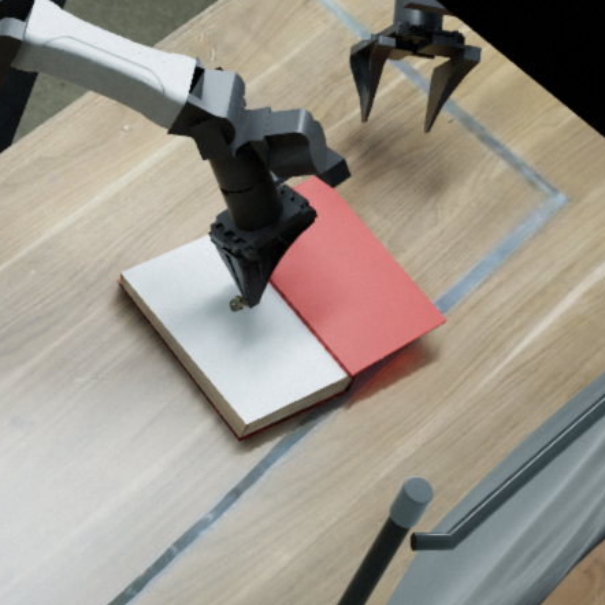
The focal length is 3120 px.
From the lens, point (600, 285) is about 12.1 feet away.
For point (268, 429) versus point (565, 479), closer to the camera is point (565, 479).
By my estimate, point (136, 487) is 10.8 feet from the camera.
Between point (516, 99) and point (132, 590), the one closer to the camera is point (132, 590).
